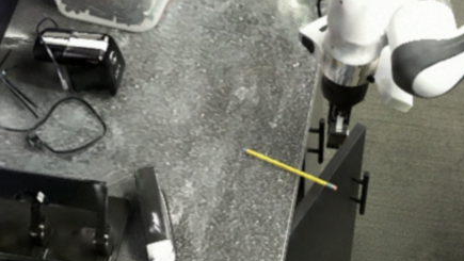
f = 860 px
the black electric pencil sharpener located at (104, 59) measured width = 0.4 ft
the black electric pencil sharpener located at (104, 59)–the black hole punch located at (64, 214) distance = 1.0 ft
